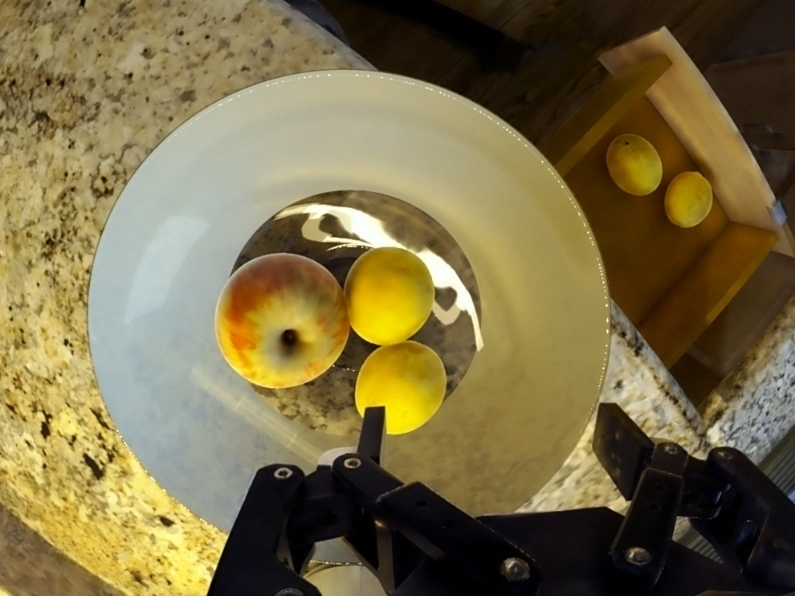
> What's the minimum gripper opening that fits around the small yellow lemon located at <373, 298>?
(a) 11.0 cm (b) 7.7 cm (c) 15.9 cm (d) 5.3 cm
(d)
> Give the depth of the small yellow lemon located at <373, 298> relative to the camera.
(a) 51.1 cm (b) 24.9 cm
(b)
